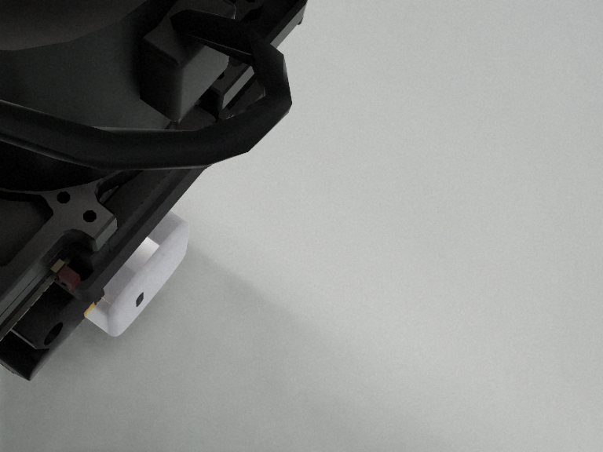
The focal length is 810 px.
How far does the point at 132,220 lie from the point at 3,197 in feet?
0.08

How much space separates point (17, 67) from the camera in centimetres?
11.3

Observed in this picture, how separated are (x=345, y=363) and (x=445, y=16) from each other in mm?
157

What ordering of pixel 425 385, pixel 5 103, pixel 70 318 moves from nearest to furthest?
pixel 5 103 < pixel 70 318 < pixel 425 385

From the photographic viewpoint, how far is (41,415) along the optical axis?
25.7 centimetres

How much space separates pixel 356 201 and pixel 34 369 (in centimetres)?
15.6

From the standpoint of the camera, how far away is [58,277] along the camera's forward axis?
0.16 metres

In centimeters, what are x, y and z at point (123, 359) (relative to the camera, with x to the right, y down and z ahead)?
(-5.9, 4.4, 26.8)

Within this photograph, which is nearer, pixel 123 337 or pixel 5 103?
pixel 5 103

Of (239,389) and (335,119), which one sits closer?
(239,389)

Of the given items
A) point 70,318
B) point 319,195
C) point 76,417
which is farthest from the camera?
point 319,195

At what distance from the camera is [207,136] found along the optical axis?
0.265 feet

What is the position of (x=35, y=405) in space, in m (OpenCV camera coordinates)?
(-0.085, 0.057, 0.258)

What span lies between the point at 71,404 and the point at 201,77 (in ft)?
0.53

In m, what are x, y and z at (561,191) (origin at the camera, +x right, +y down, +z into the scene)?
(0.103, -0.014, 0.319)

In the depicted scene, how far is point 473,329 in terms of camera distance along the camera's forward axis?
0.956ft

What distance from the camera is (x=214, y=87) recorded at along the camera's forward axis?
0.16m

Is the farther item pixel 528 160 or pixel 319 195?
pixel 528 160

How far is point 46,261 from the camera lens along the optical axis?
0.15 meters

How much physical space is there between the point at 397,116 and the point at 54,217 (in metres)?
0.20

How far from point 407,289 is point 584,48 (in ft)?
0.46

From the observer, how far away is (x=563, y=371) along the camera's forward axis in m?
0.29

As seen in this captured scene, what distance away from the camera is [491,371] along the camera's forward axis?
0.29m
